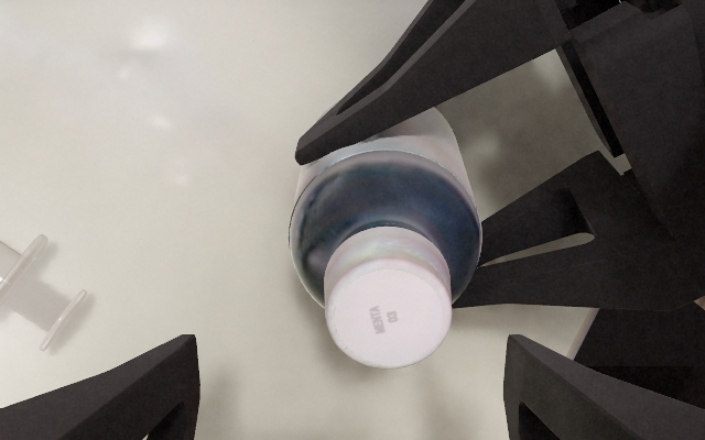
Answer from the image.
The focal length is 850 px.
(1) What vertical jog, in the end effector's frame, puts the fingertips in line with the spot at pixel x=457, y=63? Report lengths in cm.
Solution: 4.9 up
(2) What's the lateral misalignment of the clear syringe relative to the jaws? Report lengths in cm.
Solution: 9.5 left
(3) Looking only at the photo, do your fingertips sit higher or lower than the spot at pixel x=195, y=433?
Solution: higher
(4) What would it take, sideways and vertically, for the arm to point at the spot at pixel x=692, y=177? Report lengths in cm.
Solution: 7.9 right, 2.4 up
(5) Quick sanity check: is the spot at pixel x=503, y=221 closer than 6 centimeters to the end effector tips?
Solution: no
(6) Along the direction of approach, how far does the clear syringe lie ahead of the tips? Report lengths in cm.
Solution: 8.1
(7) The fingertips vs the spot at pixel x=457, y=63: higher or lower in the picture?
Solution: lower
